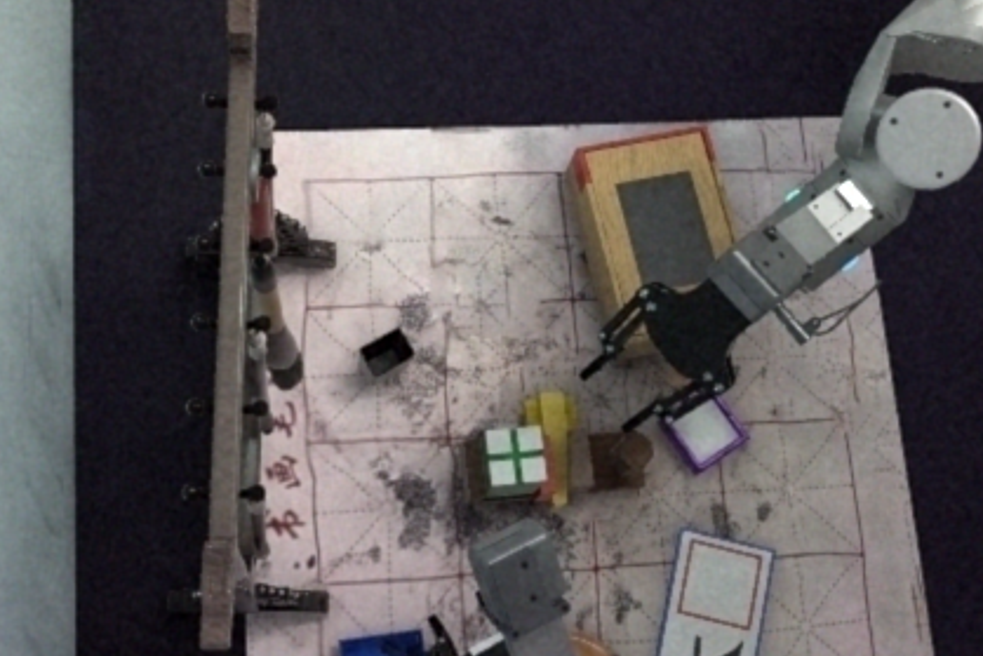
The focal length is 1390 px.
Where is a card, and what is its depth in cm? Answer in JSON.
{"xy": [734, 570], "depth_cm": 102.5}
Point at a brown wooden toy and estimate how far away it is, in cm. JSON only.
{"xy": [626, 471], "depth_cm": 100.2}
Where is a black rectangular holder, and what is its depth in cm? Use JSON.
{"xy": [391, 349], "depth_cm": 103.9}
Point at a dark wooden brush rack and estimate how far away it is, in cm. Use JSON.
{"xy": [231, 473], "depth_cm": 66.5}
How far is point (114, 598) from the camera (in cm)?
98.2
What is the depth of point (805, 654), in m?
1.02
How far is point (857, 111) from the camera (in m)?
0.85
